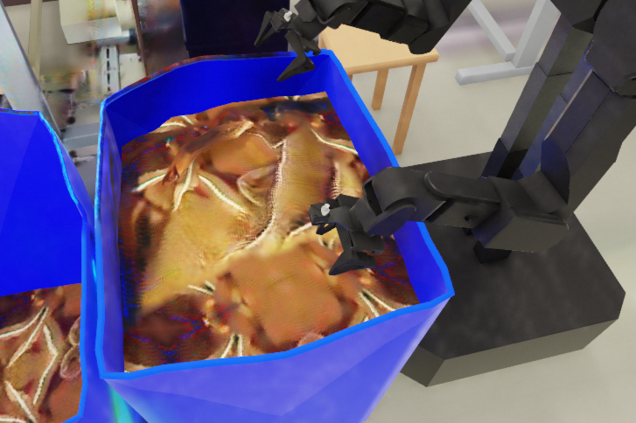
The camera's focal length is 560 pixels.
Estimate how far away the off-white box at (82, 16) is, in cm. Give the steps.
Physical size: about 23.9 cm
Endpoints: (60, 20), (118, 11)
Size in pixels = sqrt((118 - 60)^2 + (20 - 11)^2) = 59 px
Distance = focal length * physical size / size in pixels = 560 * 23.9 / 59 = 226.8 cm
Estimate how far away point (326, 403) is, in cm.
120.1
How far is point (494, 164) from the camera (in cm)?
136.4
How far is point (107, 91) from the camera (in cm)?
221.2
